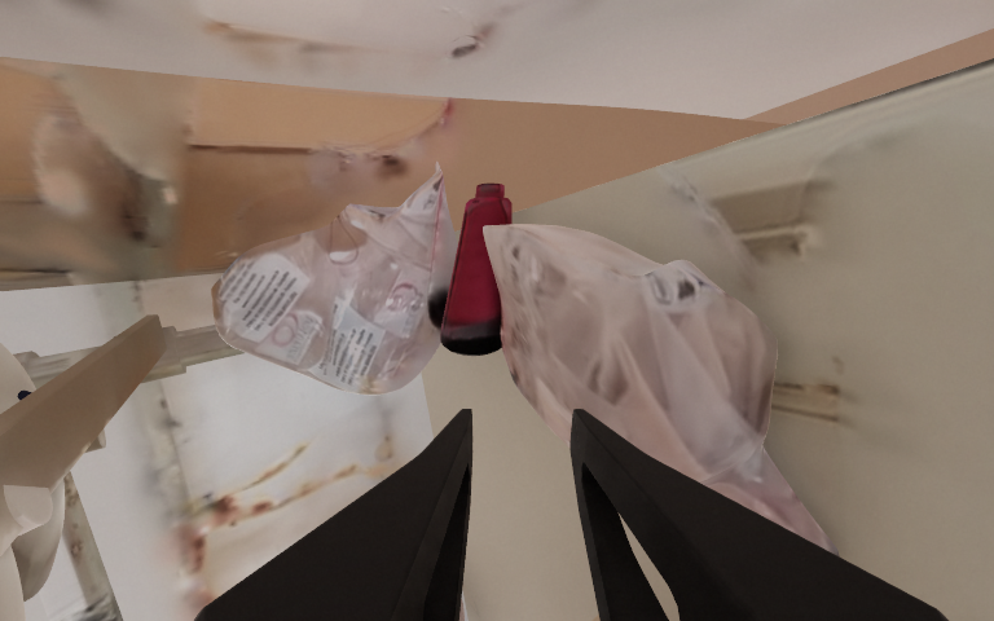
the clear bag seen at column 324, row 325 left-right relation to gripper = left
offset from gripper axis to the spot at pixel column 325, row 254 (metres) = 0.119 left, then 0.010 up
the spot at pixel column 616, row 331 gripper-relative location (metres) = 0.036 right, then 0.012 up, then 0.038 forward
L/R offset from the gripper to the spot at pixel column 603, row 404 (metres) = 0.032 right
forward distance from the fingertips along the approach axis to the clear bag seen at column 324, row 325 (metres) = 0.142
